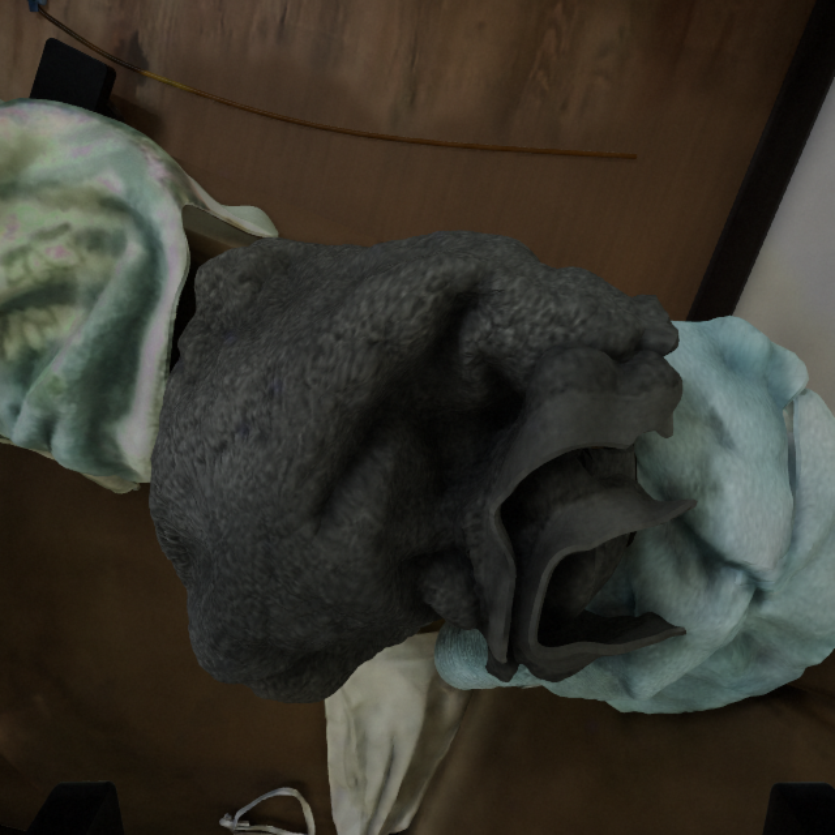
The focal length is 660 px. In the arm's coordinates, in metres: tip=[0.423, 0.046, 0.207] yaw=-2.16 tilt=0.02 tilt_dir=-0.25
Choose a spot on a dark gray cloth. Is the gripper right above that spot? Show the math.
Dark gray cloth: at (455, 415)
Where the gripper would land: (429, 466)
Gap right in the picture: about 0.010 m
Gap up in the picture: about 0.014 m
Picture right, in the arm's axes = (cos(yaw), sin(yaw)) = (cos(-2.16), sin(-2.16)) = (-0.556, -0.831)
Picture up, in the arm's axes = (-sin(yaw), cos(yaw)) = (0.831, -0.556)
Move = gap right * picture right + gap up * picture up = 0.010 * (-0.556, -0.831) + 0.014 * (0.831, -0.556) = (0.006, -0.016) m
Goal = tip + move = (0.423, 0.046) + (0.006, -0.016) = (0.429, 0.030) m
Distance to move = sqrt(0.006^2 + (-0.016)^2) = 0.017 m
Lined up (within 0.02 m)? 0.017 < 0.02, so yes
